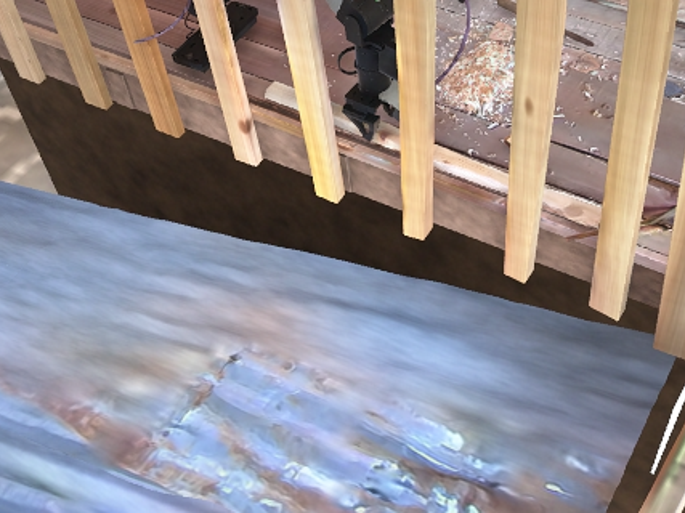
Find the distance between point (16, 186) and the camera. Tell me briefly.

Depth: 2.91m.

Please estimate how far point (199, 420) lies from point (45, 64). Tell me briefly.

Straight line: 0.88m.

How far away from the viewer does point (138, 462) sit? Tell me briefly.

Looks like 2.07m.

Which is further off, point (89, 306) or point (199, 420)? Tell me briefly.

Point (89, 306) is more distant.

